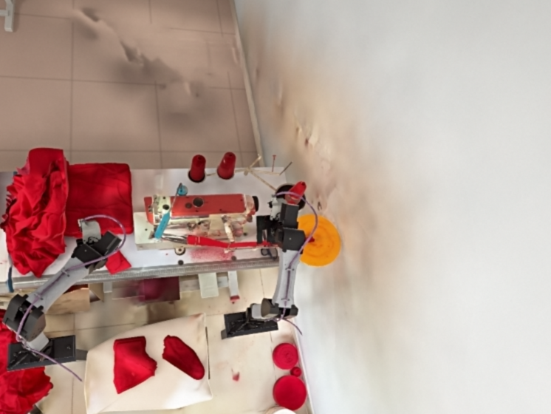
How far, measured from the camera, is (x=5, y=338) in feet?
4.787

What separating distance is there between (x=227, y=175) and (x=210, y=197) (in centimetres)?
29.8

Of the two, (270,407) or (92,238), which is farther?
(270,407)

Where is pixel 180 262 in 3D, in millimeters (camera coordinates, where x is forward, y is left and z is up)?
(1576, 416, -240)

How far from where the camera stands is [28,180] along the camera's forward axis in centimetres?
128.9

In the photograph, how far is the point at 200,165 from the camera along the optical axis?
1.561 metres

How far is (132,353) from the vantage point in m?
1.574

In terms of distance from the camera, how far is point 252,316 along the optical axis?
1.404 meters

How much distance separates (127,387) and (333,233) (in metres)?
1.128

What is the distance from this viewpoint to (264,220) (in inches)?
50.93

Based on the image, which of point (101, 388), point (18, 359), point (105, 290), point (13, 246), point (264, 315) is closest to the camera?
point (264, 315)

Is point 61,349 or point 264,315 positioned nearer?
point 264,315

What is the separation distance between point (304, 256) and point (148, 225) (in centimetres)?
66.3

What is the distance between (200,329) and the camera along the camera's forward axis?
1750 mm

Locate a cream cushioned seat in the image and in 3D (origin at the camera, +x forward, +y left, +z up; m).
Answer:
(180,388), at (1.609, 0.436, -0.824)

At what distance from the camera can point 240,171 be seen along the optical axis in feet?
5.805

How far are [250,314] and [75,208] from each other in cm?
82.3

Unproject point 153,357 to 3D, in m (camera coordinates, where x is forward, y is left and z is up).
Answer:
(1.626, 0.565, -0.688)
